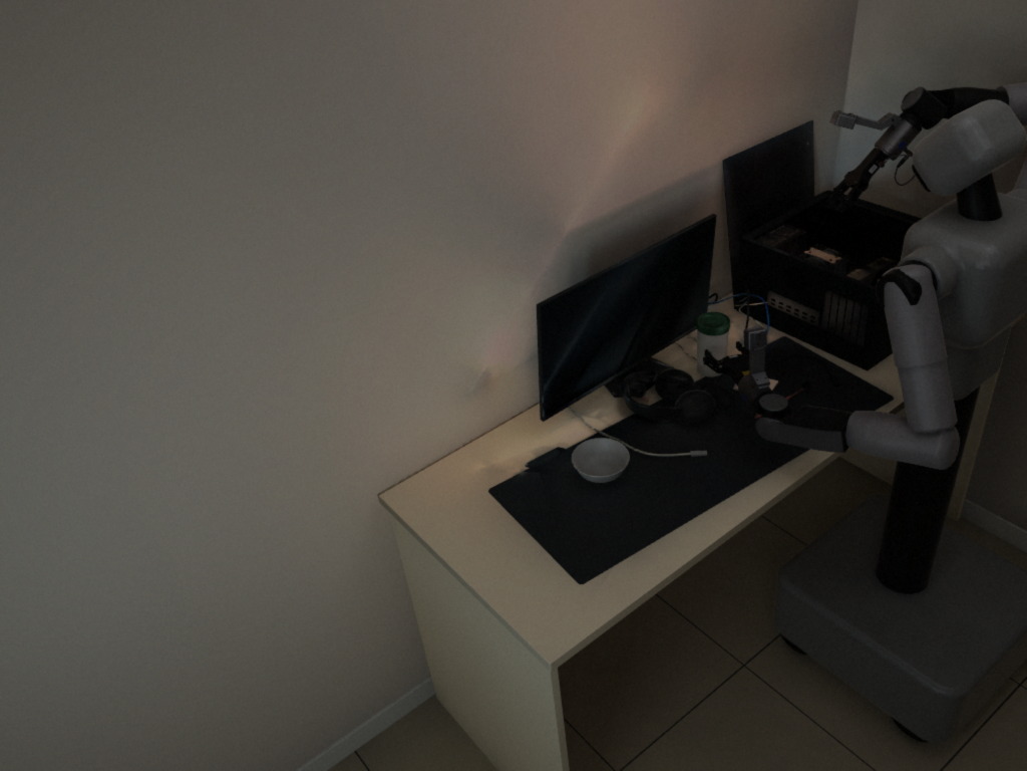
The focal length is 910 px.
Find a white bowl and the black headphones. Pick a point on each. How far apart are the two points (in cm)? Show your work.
White bowl: pixel (612, 464), depth: about 198.9 cm
Black headphones: pixel (682, 387), depth: about 212.6 cm
Offset in the image plane: about 24.7 cm
Depth offset = 212.6 - 198.9 = 13.7 cm
Straight-line distance = sqrt(offset in the image plane^2 + depth offset^2) = sqrt(24.7^2 + 13.7^2) = 28.2 cm
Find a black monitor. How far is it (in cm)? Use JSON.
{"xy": [598, 309], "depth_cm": 201.0}
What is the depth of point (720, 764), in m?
2.225
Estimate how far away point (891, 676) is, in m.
2.150
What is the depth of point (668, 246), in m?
2.066
